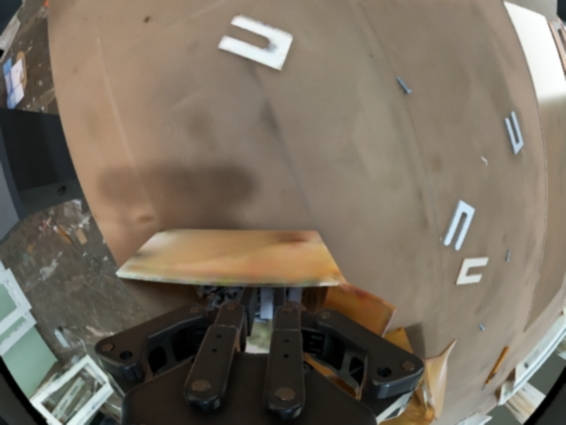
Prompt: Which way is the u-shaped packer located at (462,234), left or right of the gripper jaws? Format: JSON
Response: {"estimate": "right"}

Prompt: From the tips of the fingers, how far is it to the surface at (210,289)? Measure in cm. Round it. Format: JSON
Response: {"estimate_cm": 5}

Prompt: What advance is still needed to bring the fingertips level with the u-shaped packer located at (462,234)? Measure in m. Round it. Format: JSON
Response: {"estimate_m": 0.07}

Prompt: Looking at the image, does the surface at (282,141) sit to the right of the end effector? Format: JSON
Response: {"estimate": true}

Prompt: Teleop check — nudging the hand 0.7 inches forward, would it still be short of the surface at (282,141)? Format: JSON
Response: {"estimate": true}

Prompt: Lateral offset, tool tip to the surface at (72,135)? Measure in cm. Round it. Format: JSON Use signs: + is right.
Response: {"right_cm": -18}

